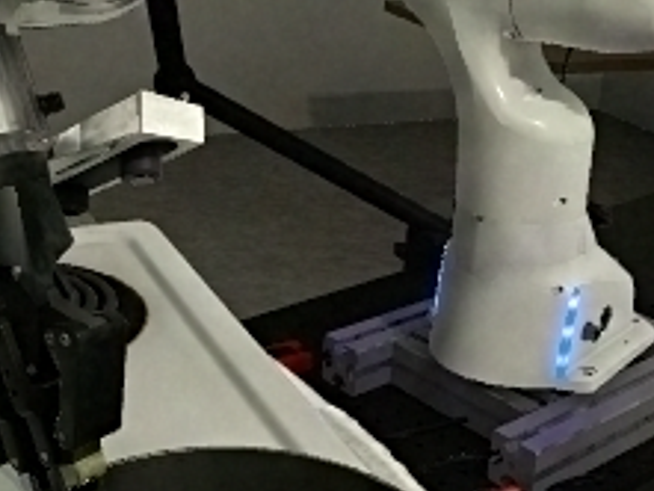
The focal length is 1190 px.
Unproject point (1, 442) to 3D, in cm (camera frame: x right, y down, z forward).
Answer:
(-15.1, 9.1, 56.6)

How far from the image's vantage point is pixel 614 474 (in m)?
0.967

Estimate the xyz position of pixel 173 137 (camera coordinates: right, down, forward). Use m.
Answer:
(-0.073, -0.052, 0.571)

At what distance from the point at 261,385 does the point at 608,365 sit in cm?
38.9

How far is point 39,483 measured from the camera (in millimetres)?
551

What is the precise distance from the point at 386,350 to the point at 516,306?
0.150 m

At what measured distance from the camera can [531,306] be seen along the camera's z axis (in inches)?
38.18

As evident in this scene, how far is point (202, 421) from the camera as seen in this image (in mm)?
709

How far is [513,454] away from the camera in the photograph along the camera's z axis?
3.050ft

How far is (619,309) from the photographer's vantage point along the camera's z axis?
1.056m

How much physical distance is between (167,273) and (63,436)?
0.377 meters

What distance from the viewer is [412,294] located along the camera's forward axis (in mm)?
1309

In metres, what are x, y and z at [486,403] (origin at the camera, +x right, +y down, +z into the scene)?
(0.134, 0.132, 0.998)

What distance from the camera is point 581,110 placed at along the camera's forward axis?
0.949 m

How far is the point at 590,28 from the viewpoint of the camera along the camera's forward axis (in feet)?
2.856
